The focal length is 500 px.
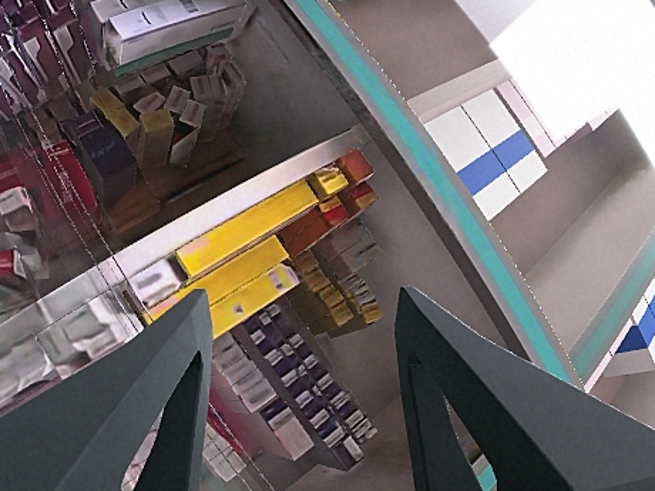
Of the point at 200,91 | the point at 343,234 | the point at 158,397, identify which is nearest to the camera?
the point at 158,397

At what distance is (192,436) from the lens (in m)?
0.09

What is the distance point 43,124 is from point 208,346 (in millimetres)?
515

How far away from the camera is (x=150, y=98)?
53.8 cm

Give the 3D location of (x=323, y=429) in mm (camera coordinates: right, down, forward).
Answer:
(-3, 196, 511)

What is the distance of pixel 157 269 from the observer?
36.8cm

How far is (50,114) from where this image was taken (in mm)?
504

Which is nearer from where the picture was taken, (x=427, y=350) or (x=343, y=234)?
(x=427, y=350)

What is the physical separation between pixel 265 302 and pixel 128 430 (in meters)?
0.37

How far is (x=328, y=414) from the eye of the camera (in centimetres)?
52.0

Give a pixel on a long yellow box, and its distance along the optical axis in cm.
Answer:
(202, 261), 38.1 cm

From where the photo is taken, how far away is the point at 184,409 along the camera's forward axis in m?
0.10

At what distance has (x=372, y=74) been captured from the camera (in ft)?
1.49

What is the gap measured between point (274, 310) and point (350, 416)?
14.6cm

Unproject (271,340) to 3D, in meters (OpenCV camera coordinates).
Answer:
(-0.059, 0.101, 0.521)

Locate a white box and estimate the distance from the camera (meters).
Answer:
(133,44), 0.412 meters

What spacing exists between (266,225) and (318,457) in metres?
0.31

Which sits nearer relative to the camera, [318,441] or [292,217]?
[292,217]

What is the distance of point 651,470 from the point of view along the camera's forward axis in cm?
4.2
